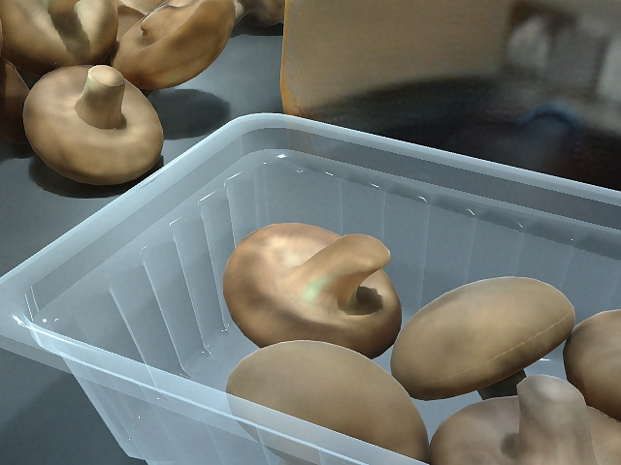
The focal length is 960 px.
| distance camera to the brown mushroom located at 526,316 | 0.20 m |
| sensor-to-spot at pixel 586,374 distance | 0.20 m |
| the spot at pixel 516,402-the spot at pixel 564,48 closer to camera | the spot at pixel 516,402 |
| measured depth of the spot at pixel 292,334 | 0.22 m |
| depth of the spot at pixel 392,339 | 0.23 m |
| 3D distance between the brown mushroom located at 526,316 and the spot at pixel 564,48 | 0.10 m |
